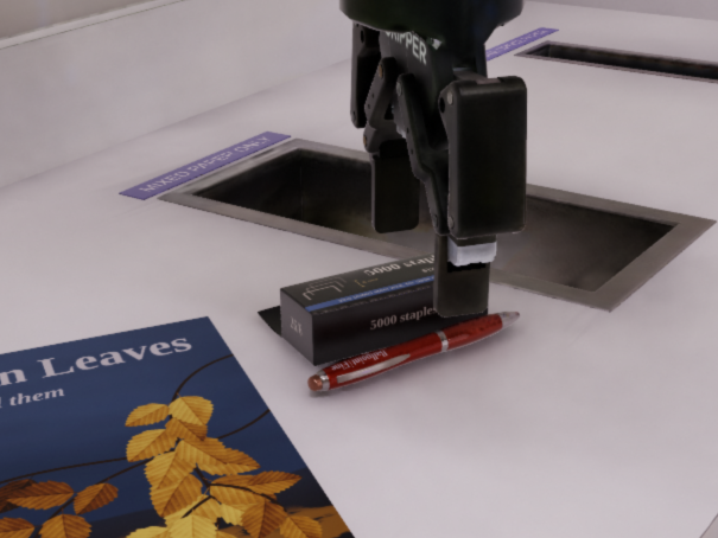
<question>Please report the distance between the lens and the red pen at column 455, row 335.</question>
<answer>The camera's distance to the red pen at column 455, row 335 comes out to 650 millimeters.</answer>
<question>Estimate how far from the lens the point at column 303, row 536 is.</question>
<answer>The camera is separated from the point at column 303, row 536 by 436 millimeters.</answer>
<question>Work out how far the point at column 406, row 192 is from the camera's viewpoint.</question>
<answer>The range from the camera to the point at column 406, row 192 is 586 millimeters.</answer>
<question>From where this photo was taken, how far away is the point at column 293, row 346?</question>
<answer>The camera depth at the point at column 293, row 346 is 659 millimeters.</answer>
<question>How much distance separates the camera from the point at column 682, row 378?</question>
<answer>Looking through the camera, the point at column 682, row 378 is about 627 millimeters away.</answer>
